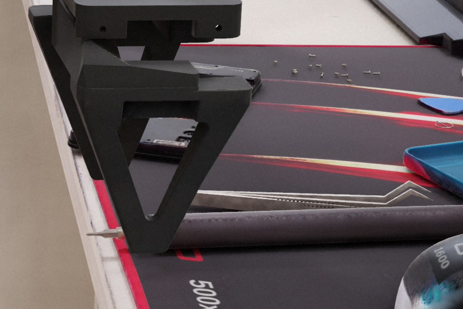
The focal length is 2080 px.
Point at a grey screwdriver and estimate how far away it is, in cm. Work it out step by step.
Location: (193, 236)
Opposite edges: (314, 209), (315, 243)
Span in pixels = sqrt((315 - 314)^2 + (243 - 209)^2) = 34 px
True span: about 1.6 cm
Distance = focal length * true span / span in pixels = 2080 * 1.6 / 34 = 97.9 cm
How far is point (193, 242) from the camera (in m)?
0.959
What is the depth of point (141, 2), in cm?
79.2
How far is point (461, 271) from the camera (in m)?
0.867
